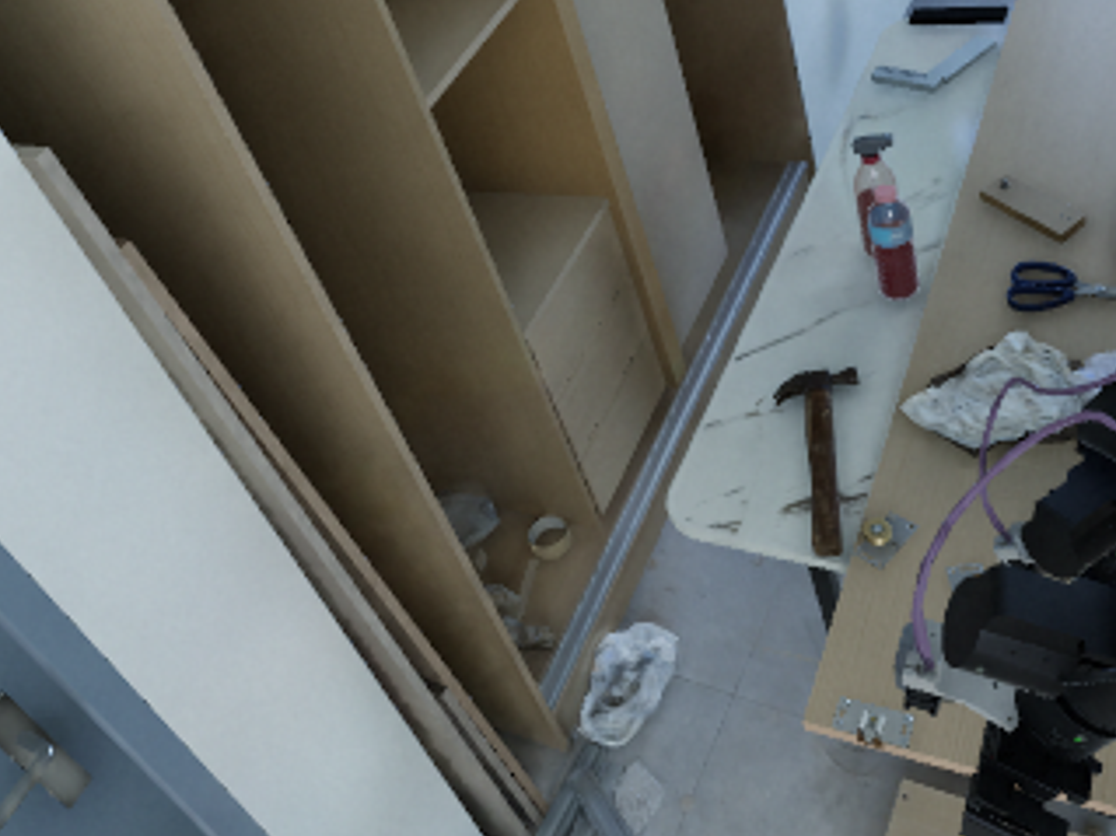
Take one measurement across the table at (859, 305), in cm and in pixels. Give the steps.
True size ~ 23.4 cm
Opposite edges: (766, 278), (919, 323)
Apparent size = sqrt((919 - 766)**2 + (323 - 278)**2) = 159 px
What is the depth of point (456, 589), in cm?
185.0
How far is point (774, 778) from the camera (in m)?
1.946
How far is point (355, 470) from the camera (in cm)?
173.2
